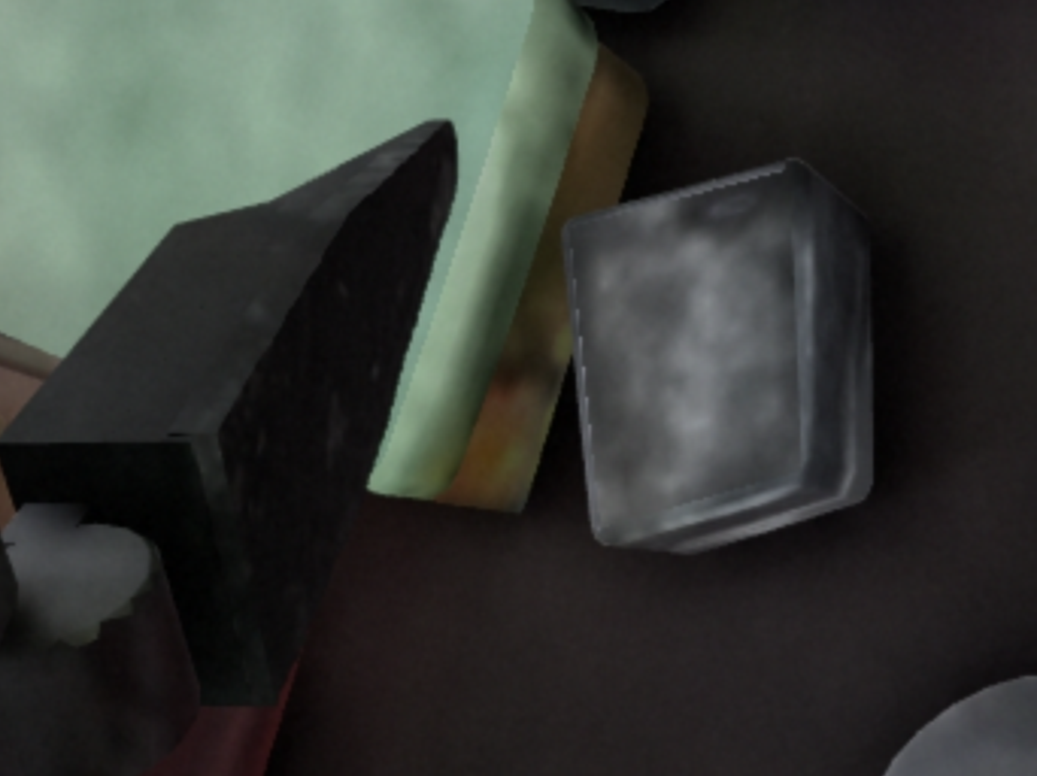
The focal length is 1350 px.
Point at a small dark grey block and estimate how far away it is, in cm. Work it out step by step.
Location: (695, 438)
Edges: (710, 179), (746, 536)
Apparent size = √((746 - 710)² + (536 - 179)²) = 359 px
Actual size ≈ 5.4 cm
Distance from the camera = focal length · actual size / apparent size = 1350 · 5.4 / 359 = 20.3 cm
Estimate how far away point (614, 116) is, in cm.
23.5
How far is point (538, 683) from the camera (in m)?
0.226
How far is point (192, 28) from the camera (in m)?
0.238
